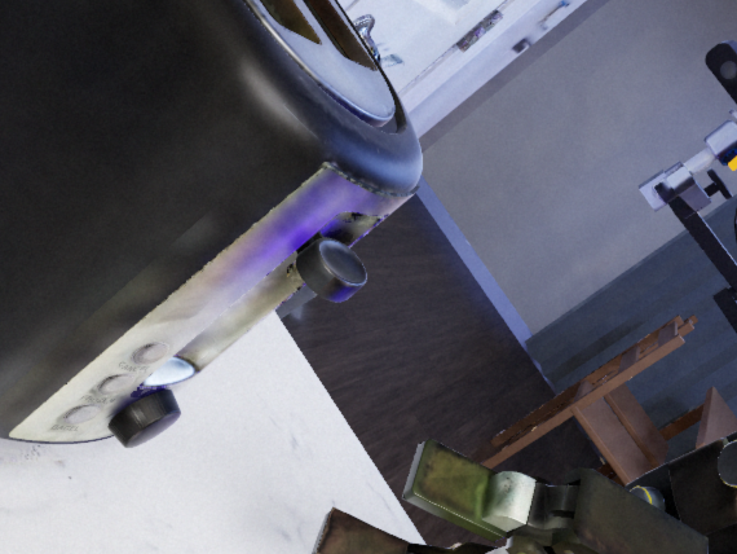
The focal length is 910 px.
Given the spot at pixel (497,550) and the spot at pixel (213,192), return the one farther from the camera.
the spot at pixel (497,550)
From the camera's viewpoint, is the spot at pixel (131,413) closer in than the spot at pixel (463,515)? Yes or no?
no
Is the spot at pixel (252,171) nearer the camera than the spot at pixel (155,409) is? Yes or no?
yes
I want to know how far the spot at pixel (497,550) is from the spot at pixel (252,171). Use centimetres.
17.9 centimeters
